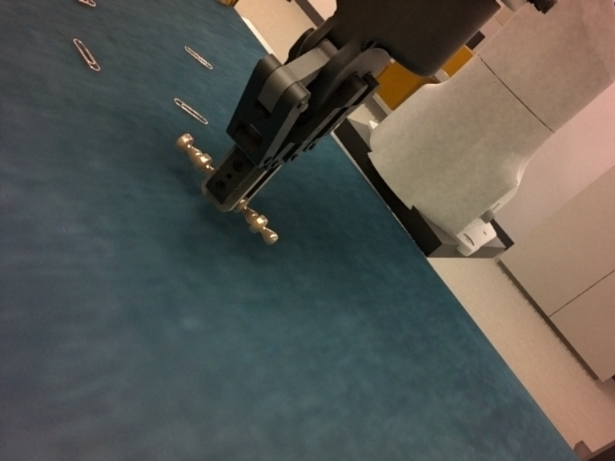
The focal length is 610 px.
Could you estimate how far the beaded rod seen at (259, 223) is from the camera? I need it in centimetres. approx. 34.4 centimetres
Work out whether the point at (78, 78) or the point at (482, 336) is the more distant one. the point at (482, 336)
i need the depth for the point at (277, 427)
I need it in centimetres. approx. 28.1 centimetres
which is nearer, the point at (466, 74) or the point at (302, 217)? the point at (302, 217)
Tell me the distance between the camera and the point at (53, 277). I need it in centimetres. approx. 24.9 centimetres
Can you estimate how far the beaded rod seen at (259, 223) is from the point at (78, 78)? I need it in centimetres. approx. 14.1 centimetres
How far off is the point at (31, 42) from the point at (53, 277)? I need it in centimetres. approx. 17.7 centimetres
